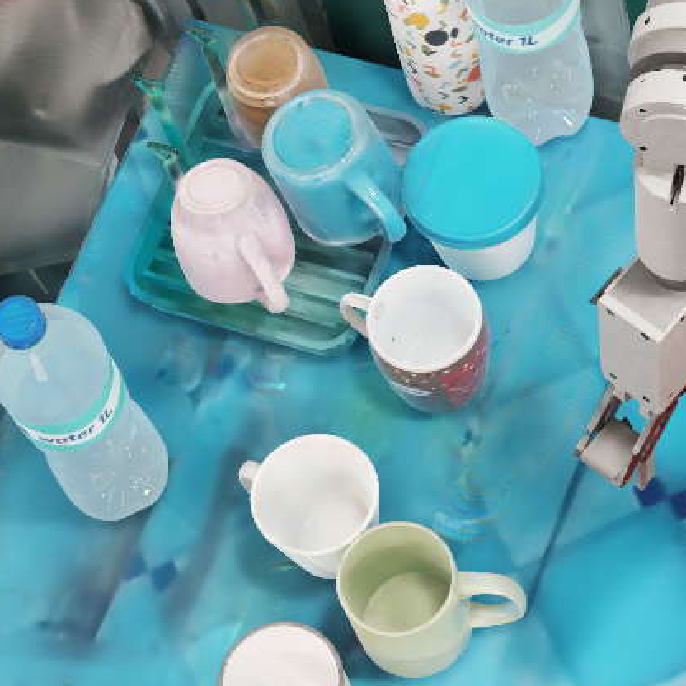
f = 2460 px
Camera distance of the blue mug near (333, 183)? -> Looks like 1.70m.
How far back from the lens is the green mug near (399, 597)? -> I'd say 1.72m.
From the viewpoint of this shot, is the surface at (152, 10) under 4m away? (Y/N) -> Y
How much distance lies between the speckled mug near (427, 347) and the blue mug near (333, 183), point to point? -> It comes to 0.17m.
